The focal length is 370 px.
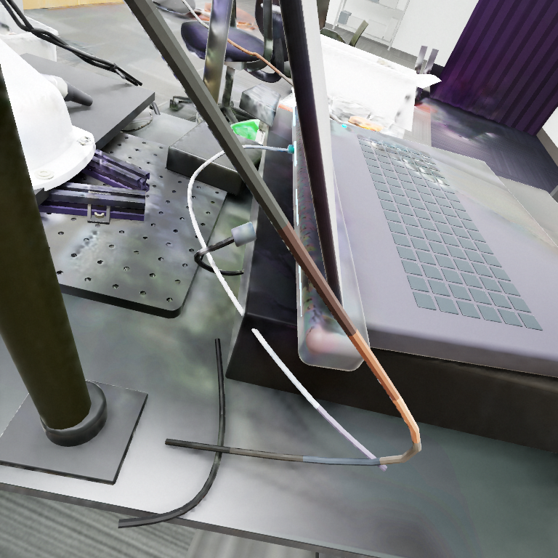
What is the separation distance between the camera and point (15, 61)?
1.160 feet

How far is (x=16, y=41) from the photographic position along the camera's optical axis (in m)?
1.913

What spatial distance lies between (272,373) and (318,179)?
0.194m

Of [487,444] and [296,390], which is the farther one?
[487,444]

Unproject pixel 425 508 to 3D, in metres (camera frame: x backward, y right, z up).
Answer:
(-0.283, 0.113, -0.178)

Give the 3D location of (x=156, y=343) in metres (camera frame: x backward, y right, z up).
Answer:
(-0.325, -0.109, -0.057)

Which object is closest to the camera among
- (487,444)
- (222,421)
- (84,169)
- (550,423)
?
(222,421)

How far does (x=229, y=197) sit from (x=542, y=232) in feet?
1.281

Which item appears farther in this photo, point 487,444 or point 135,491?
point 487,444

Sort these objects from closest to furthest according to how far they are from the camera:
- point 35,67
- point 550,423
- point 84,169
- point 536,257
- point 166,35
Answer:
point 166,35
point 550,423
point 536,257
point 84,169
point 35,67

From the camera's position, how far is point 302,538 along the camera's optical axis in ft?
0.815

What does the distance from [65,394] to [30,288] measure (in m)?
0.088

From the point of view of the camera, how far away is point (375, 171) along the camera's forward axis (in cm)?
42.3

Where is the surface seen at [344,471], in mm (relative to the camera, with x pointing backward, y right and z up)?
(-287, 51, -151)

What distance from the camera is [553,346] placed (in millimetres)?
278

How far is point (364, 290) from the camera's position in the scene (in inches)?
10.52

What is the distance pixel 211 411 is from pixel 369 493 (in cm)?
13.7

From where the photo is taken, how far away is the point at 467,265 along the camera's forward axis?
327 mm

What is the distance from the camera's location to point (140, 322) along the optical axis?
33.5 centimetres

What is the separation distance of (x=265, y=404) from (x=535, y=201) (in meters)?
0.529

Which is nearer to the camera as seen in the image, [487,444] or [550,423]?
[550,423]

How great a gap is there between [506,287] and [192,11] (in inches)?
30.17

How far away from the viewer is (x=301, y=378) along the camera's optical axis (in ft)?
1.000
